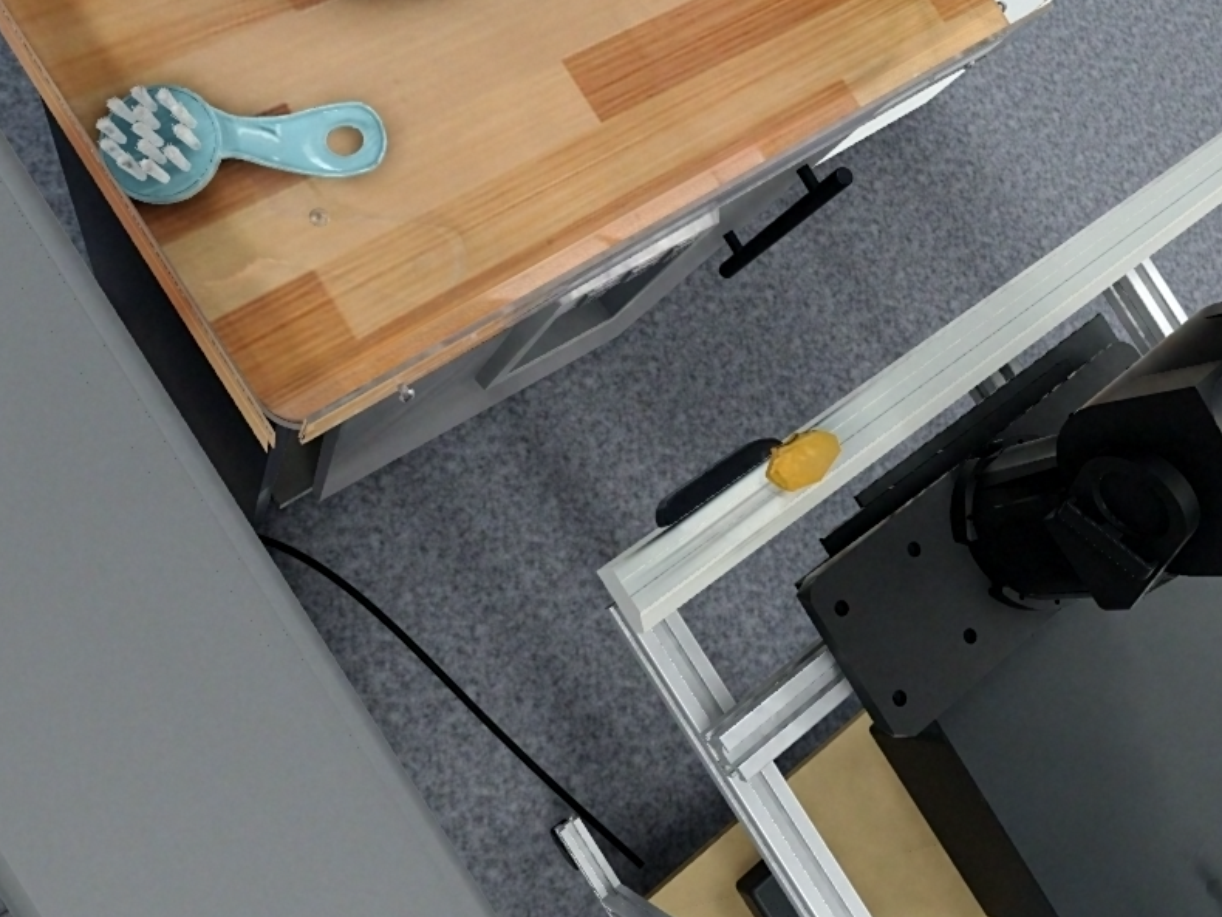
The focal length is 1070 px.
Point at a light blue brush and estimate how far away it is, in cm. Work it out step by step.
Position in the image: (150, 156)
Edges: (97, 141), (385, 153)
Apparent size = sqrt((385 - 97)^2 + (153 - 141)^2) = 288 px
True size: about 9.5 cm
Depth = focal length * true size / apparent size = 1070 * 9.5 / 288 = 35.3 cm
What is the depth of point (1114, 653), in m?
0.46
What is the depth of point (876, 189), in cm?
120.8
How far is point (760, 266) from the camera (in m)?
1.14
